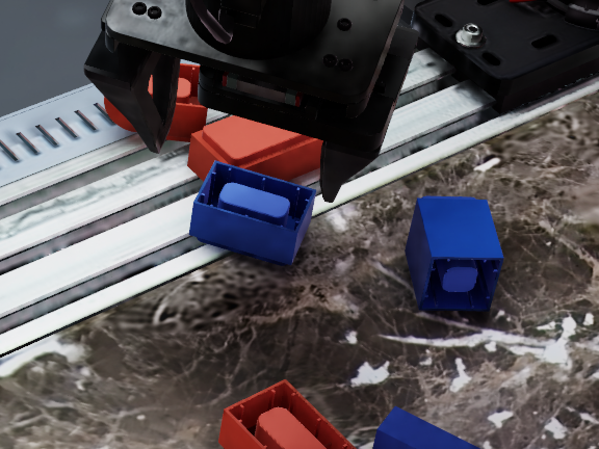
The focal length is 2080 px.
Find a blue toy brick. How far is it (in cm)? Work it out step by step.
Location: (446, 272)
Opposite edges: (453, 310), (455, 196)
Size in the image = sqrt((455 - 453)^2 + (310 - 196)^2) = 114 px
Physical size ≈ 5.0 cm
Depth = focal length * physical size / size in the image = 2080 * 5.0 / 114 = 91.2 cm
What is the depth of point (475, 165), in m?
0.99
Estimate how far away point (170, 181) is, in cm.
95.3
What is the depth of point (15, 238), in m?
0.91
